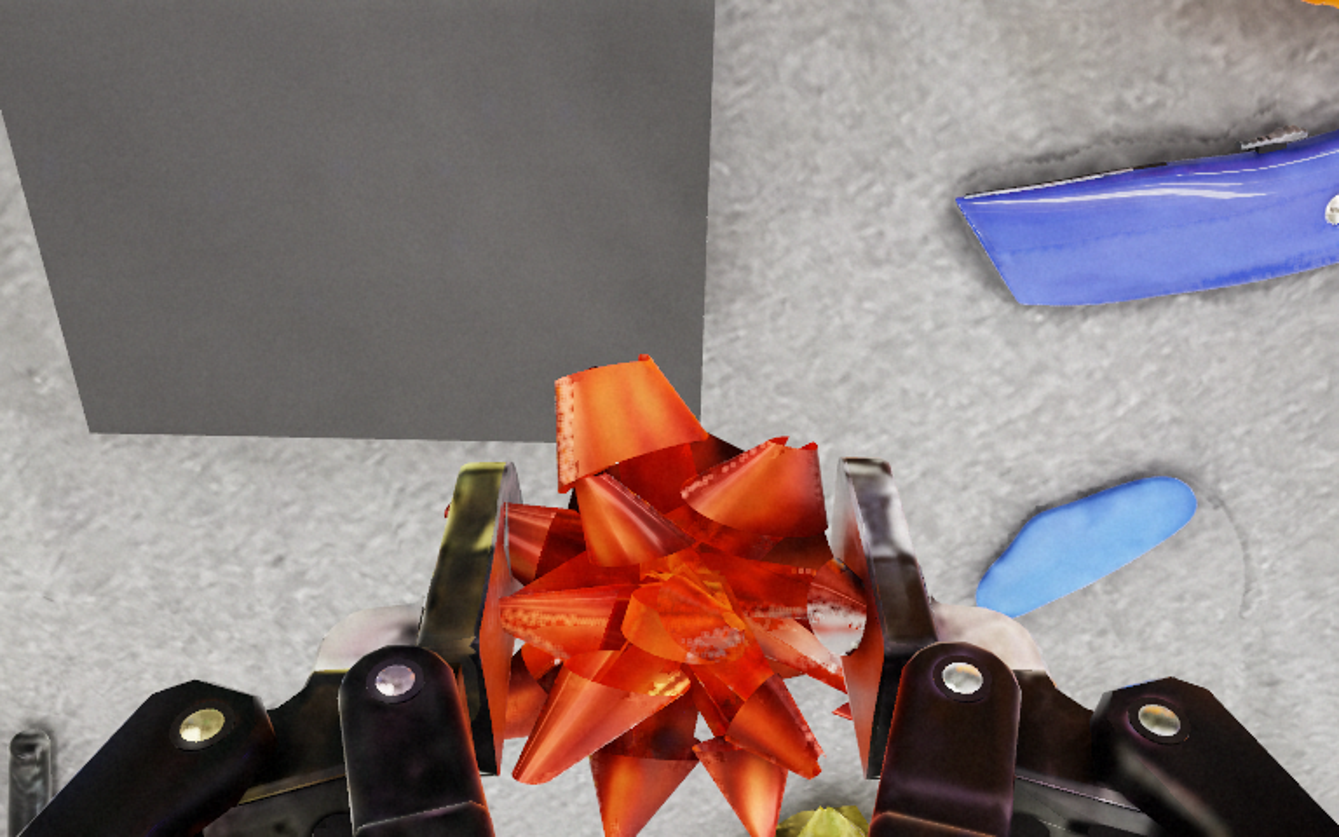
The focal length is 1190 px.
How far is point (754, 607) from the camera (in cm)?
16.3
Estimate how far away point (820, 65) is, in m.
0.269
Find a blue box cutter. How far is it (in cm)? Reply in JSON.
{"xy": [1182, 250], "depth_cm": 27.6}
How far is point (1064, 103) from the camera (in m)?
0.275
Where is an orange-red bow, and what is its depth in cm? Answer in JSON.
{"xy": [719, 628], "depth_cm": 13.4}
